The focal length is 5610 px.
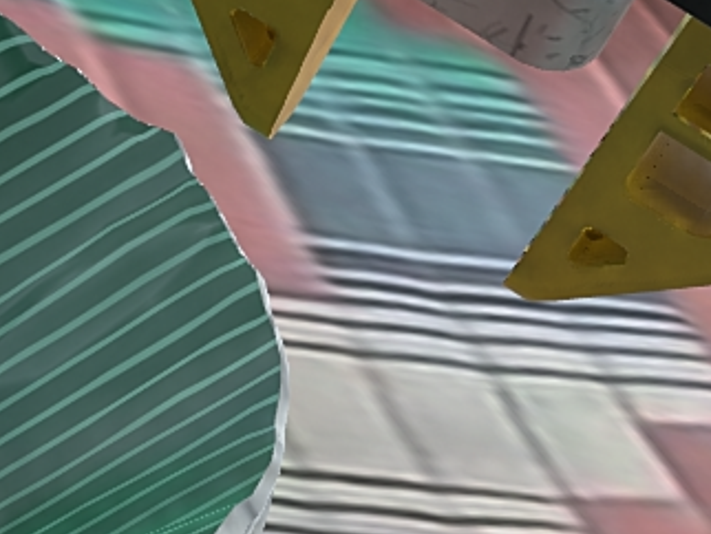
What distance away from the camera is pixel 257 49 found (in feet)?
1.894

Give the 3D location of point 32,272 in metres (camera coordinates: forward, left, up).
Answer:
(0.694, 0.040, -0.001)

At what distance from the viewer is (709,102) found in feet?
1.845

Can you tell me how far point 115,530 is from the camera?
0.623 metres

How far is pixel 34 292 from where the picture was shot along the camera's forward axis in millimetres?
689

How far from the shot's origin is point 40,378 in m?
0.673

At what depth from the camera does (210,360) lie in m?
0.657

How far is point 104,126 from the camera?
2.331ft

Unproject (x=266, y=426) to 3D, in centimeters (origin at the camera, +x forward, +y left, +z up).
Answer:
(63.4, 1.0, -1.8)

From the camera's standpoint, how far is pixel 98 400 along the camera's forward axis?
0.662 m

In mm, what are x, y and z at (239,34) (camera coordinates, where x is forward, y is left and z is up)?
(573, 12, 24)

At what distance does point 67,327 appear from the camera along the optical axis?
0.680 m
